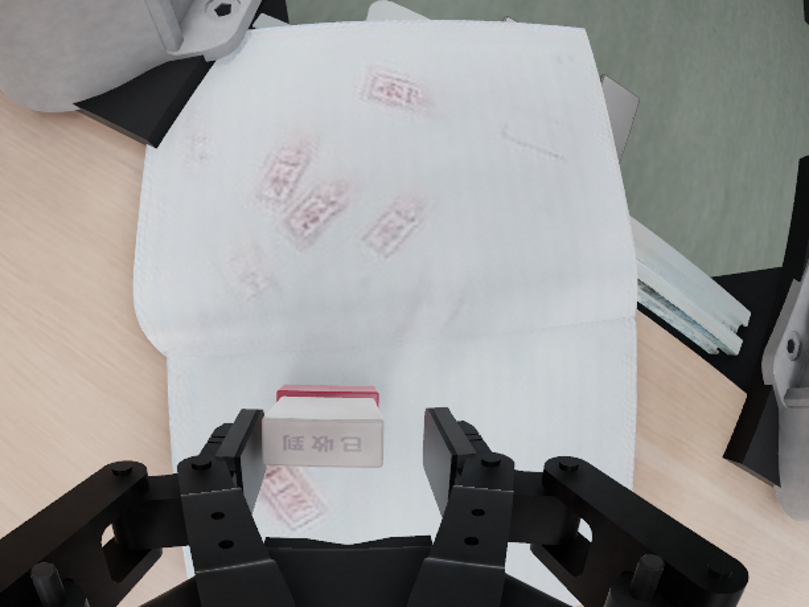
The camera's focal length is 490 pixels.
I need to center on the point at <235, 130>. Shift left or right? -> left
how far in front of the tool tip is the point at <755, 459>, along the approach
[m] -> 0.025 m
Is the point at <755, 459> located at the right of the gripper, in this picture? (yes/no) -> yes
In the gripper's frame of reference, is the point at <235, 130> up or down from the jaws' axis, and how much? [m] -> up by 0.110 m
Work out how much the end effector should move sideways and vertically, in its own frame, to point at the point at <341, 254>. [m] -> left by 0.001 m, up by 0.056 m
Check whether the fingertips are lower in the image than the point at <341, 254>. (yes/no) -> yes
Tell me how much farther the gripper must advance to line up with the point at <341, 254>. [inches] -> 2.1 in
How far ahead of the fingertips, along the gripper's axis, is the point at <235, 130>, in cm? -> 6.9 cm
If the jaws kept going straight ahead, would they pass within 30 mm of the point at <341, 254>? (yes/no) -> no
